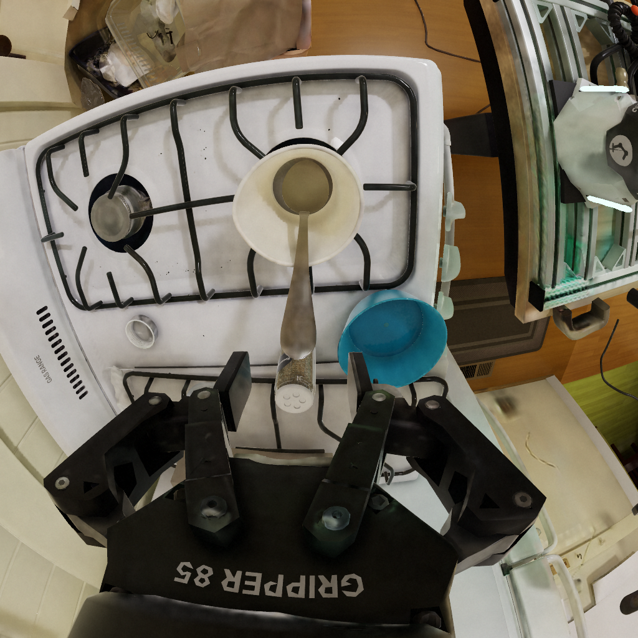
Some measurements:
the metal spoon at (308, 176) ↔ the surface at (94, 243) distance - 296mm
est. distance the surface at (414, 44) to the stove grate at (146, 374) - 1362mm
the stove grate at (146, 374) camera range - 378mm
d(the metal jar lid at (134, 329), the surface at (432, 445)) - 394mm
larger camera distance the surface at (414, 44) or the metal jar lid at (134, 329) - the surface at (414, 44)
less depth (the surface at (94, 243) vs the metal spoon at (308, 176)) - the metal spoon at (308, 176)
